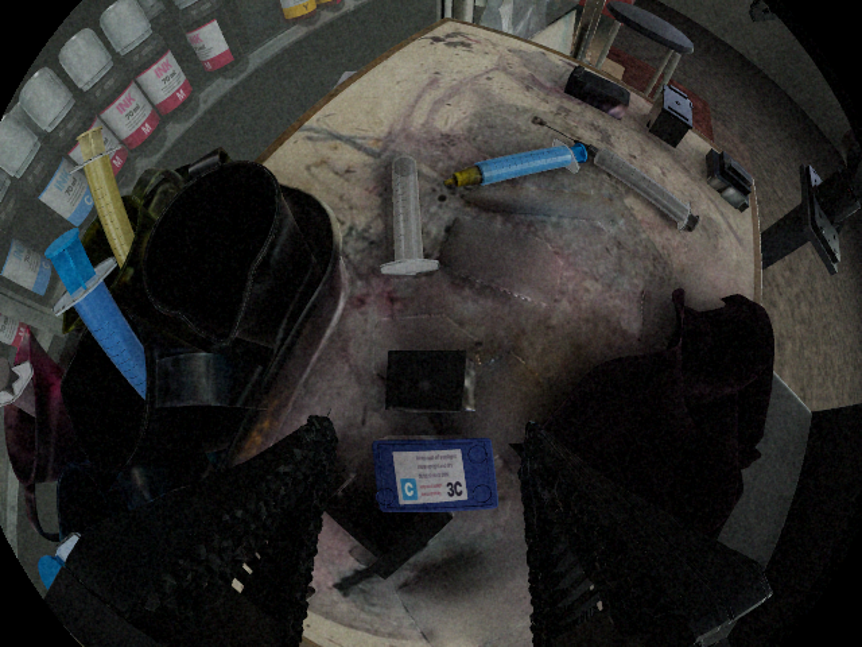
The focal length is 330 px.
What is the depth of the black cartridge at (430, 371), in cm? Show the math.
Physical span ≈ 2.5 cm
Opposite edges: (430, 350), (430, 412)
Span in the image = 412 - 350 = 62 px
Distance = focal length · physical span / span in the image = 330 · 2.5 / 62 = 13.3 cm
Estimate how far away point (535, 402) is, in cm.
15.5
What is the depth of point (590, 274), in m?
0.174
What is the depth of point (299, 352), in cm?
13.2
